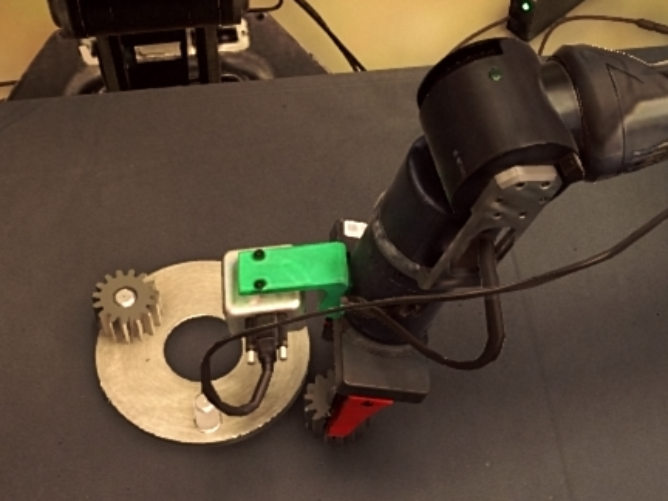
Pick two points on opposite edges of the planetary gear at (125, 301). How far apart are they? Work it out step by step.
True size ≈ 4.5 cm
Edges: (119, 269), (133, 338)
Size in the image = √((133 − 119)² + (338 − 269)²) = 70 px
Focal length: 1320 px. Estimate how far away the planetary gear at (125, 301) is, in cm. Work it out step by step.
Depth = focal length × true size ÷ size in the image = 1320 × 4.5 ÷ 70 = 84.9 cm
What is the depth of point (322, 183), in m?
0.933
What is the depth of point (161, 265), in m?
0.894
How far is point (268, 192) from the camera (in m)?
0.927
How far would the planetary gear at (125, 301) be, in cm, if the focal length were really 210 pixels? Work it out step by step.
Depth = focal length × true size ÷ size in the image = 210 × 4.5 ÷ 70 = 13.5 cm
